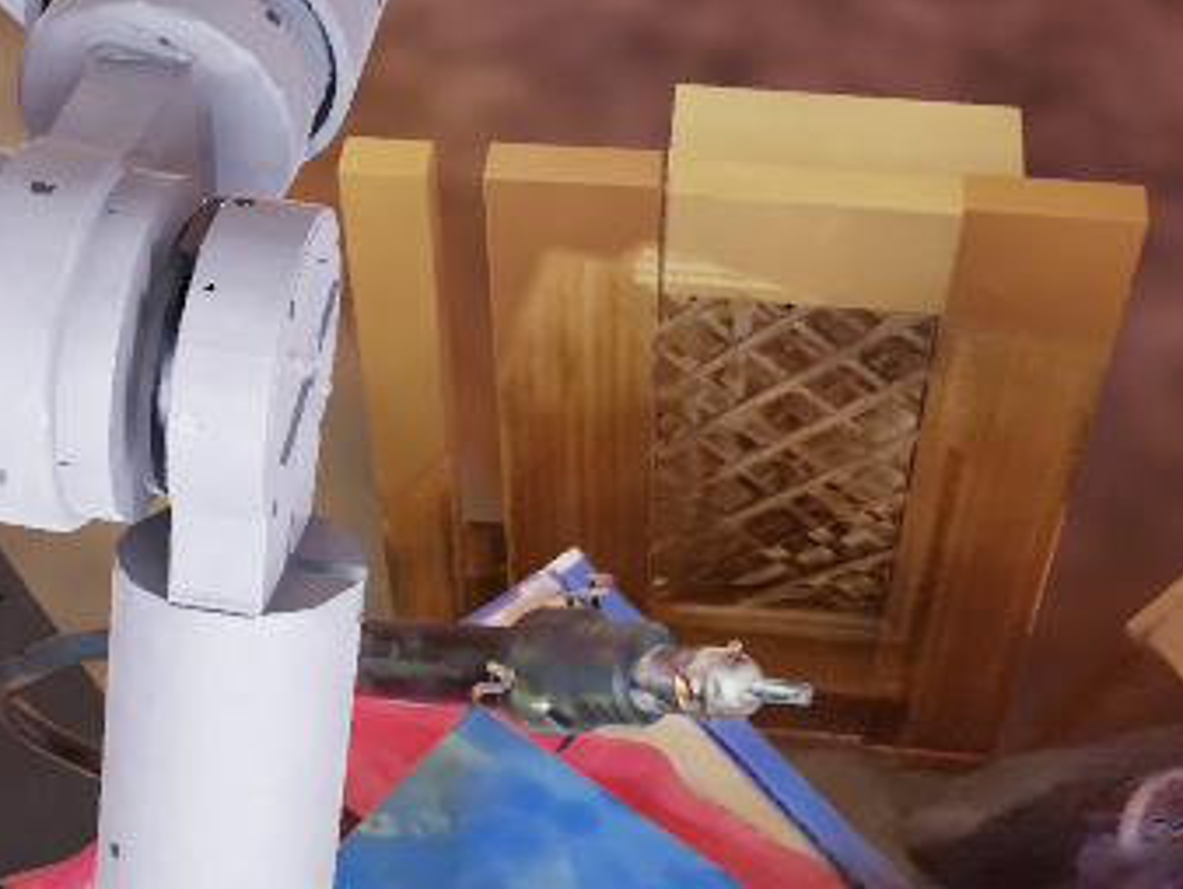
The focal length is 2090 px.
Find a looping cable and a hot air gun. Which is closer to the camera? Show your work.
Looping cable: pixel (89, 645), depth ≈ 90.1 cm
Hot air gun: pixel (603, 659), depth ≈ 70.5 cm
Compare the depths: 70.5 < 90.1
Closer to the camera: hot air gun
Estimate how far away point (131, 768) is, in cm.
40.2
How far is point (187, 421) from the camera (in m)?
0.363
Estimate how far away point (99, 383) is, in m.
0.360
